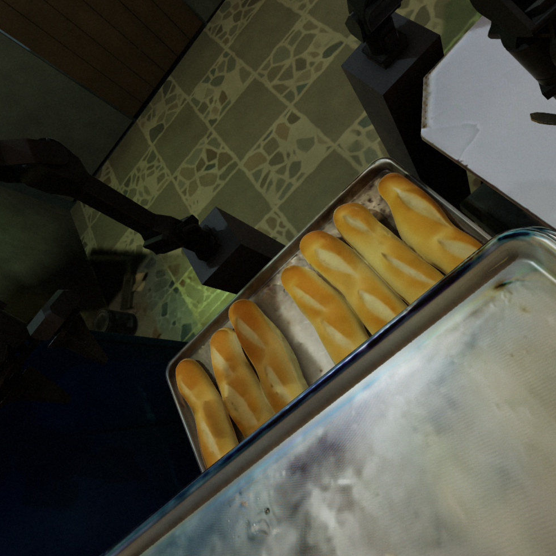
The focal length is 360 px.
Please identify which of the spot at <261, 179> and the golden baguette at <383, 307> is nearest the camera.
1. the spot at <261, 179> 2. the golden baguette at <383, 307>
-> 2.
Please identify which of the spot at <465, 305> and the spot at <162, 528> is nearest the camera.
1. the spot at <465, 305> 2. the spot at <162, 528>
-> 1.
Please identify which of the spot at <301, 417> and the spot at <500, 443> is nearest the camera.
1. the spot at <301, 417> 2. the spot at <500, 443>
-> 2.
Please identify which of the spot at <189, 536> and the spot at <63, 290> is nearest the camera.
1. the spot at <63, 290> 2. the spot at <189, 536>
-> 2.
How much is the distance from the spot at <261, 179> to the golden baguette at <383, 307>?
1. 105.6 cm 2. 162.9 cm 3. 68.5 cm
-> 2.
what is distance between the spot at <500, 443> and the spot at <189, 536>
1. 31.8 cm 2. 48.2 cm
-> 1.
